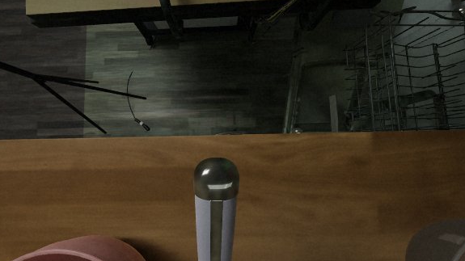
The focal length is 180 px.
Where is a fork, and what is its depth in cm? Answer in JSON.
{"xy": [213, 235], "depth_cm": 5.7}
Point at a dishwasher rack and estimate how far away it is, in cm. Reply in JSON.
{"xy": [399, 108], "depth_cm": 52.9}
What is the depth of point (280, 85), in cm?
118.4
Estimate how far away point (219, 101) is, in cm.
118.6
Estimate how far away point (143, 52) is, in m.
1.22
